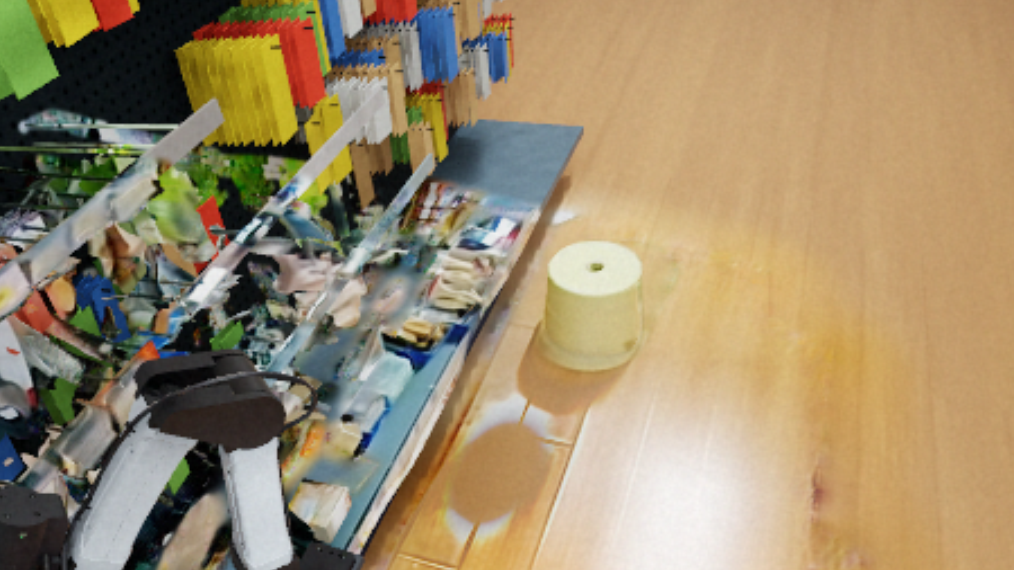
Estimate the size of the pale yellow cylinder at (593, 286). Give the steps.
True size ≈ 32.2 cm
Edges: (593, 238), (593, 355)
Apparent size = 355 - 238 = 117 px
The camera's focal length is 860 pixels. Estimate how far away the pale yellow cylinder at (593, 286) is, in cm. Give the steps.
Depth = focal length × true size / apparent size = 860 × 32.2 / 117 = 236.7 cm
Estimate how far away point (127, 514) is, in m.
0.84
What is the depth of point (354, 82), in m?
1.88
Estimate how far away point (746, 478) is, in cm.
191.8
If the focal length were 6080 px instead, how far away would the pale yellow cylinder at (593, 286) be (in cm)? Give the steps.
Depth = focal length × true size / apparent size = 6080 × 32.2 / 117 = 1673.3 cm
